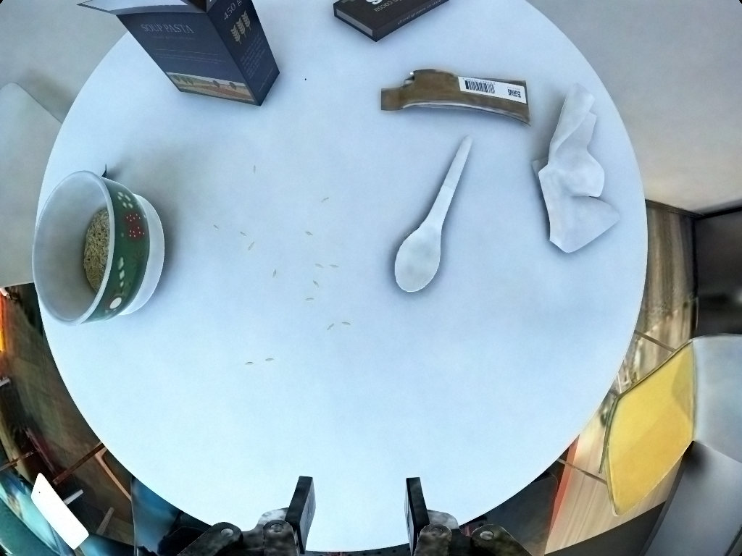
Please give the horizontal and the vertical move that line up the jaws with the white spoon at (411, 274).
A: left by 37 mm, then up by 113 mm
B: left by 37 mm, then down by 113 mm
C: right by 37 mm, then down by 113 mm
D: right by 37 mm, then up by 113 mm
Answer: D
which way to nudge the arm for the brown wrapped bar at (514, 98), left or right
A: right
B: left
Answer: A
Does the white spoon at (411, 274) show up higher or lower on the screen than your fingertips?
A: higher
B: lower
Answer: A
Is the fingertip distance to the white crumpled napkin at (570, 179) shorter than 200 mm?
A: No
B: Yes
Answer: A
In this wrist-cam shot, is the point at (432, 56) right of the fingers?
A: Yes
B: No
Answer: A
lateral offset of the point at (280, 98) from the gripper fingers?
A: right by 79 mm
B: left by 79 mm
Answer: B
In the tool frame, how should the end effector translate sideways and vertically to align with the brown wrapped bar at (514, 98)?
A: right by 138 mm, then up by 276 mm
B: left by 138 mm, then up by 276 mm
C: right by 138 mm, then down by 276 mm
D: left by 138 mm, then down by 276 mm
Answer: A
